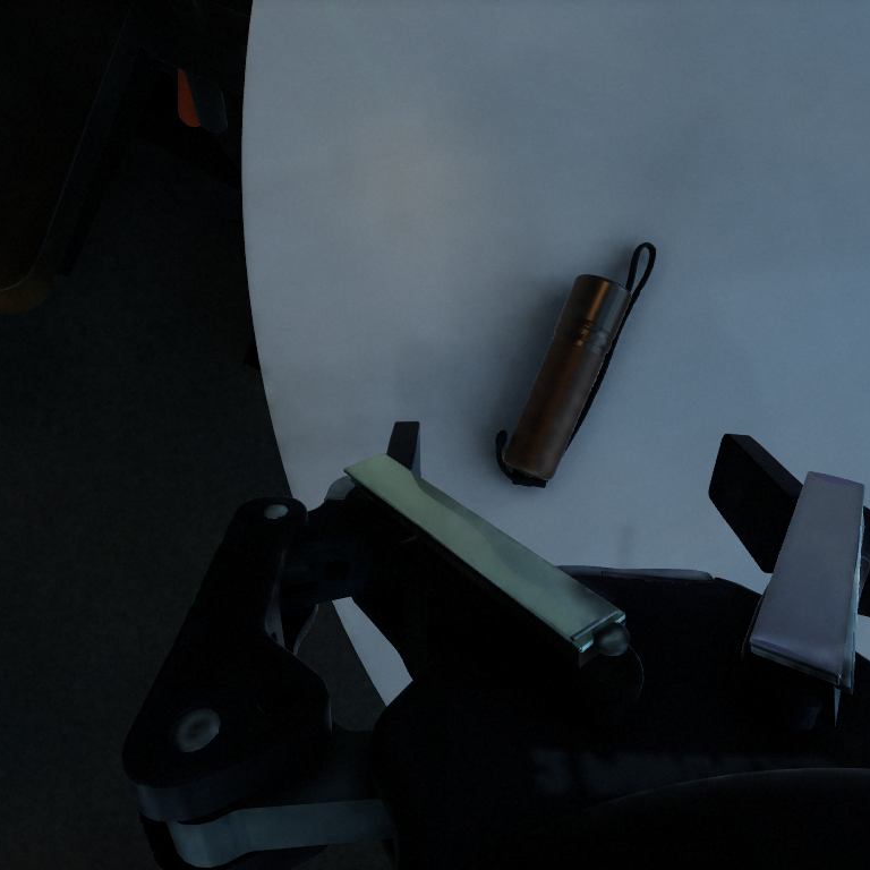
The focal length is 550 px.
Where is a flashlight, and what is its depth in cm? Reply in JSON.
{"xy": [583, 327], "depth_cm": 24.0}
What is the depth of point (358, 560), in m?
0.11
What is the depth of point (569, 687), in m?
0.07
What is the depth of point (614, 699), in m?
0.07
